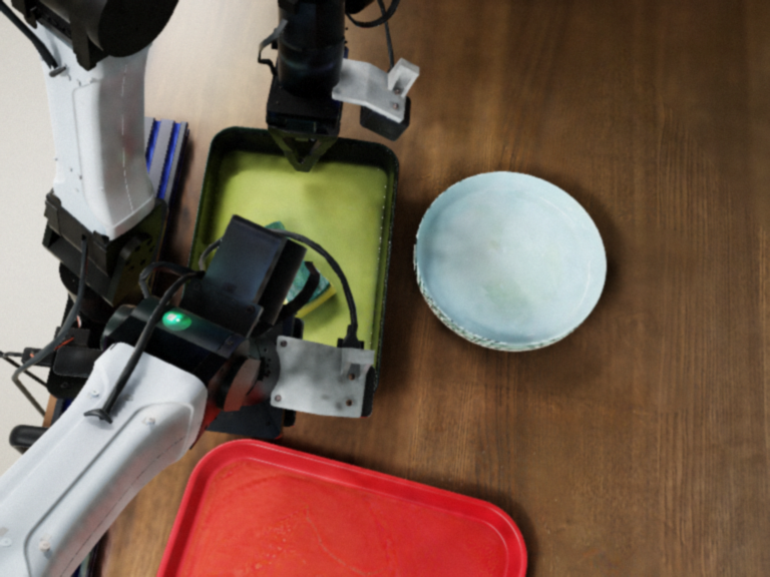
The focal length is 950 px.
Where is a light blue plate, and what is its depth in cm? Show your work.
Pixel: (549, 253)
Opposite edges: (416, 258), (605, 258)
Size in the image = 605 - 416 = 189 px
Actual size ~ 18.3 cm
Depth = focal length * actual size / size in the image = 950 * 18.3 / 189 = 92.0 cm
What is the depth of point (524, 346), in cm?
88.5
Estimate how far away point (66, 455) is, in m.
0.464
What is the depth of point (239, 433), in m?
0.729
